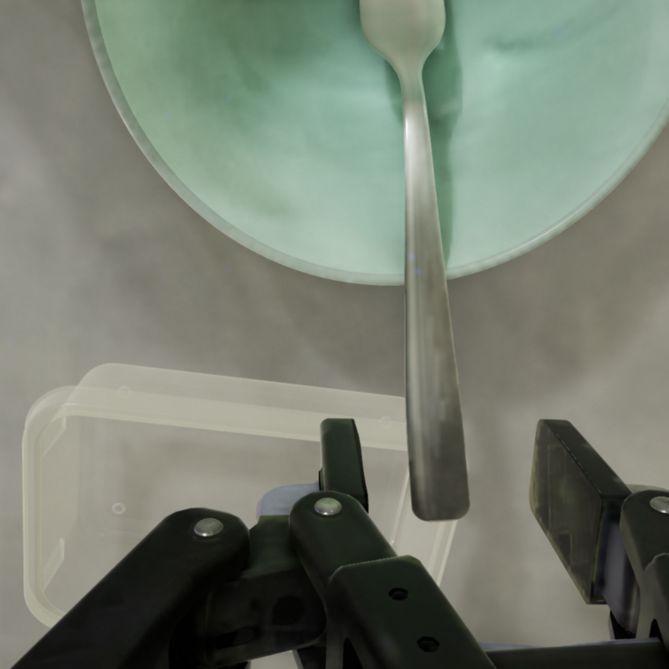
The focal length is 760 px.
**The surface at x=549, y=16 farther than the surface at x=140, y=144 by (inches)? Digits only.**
1.7

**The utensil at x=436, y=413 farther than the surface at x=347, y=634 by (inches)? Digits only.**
4.4

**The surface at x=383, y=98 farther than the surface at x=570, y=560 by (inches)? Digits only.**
4.1

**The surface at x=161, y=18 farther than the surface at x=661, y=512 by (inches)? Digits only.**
3.5

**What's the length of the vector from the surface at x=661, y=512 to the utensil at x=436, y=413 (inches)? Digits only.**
3.4

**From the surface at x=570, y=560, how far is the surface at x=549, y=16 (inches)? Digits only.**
6.5

